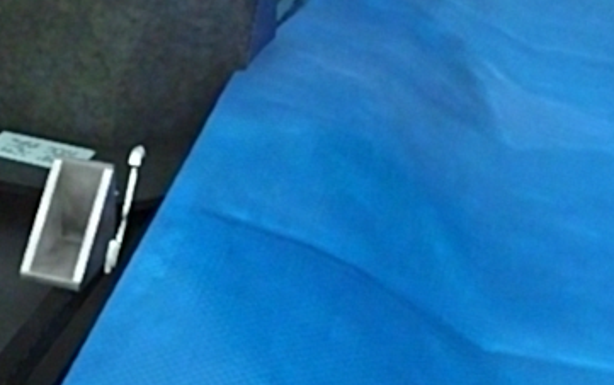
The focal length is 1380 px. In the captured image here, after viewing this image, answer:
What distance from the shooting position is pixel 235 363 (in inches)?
14.81

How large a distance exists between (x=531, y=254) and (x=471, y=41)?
0.186 metres

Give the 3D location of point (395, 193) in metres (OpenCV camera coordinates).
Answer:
(0.030, 0.000, 0.475)

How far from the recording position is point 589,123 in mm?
618

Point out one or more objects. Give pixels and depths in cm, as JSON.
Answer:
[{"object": "bracket", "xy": [79, 237], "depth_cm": 42.9}]

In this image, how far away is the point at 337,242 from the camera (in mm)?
434

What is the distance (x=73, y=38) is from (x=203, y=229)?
9.4 cm

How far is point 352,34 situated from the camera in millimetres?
592

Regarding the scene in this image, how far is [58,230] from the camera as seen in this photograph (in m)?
0.428

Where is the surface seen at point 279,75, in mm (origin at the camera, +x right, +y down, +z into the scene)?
(-10, -43, 509)

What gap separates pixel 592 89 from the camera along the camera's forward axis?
2.158 ft

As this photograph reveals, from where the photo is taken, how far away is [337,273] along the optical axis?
1.383 feet

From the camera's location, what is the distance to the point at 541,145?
591 mm

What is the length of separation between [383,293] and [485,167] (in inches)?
5.33

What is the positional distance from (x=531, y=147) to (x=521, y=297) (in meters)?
0.131
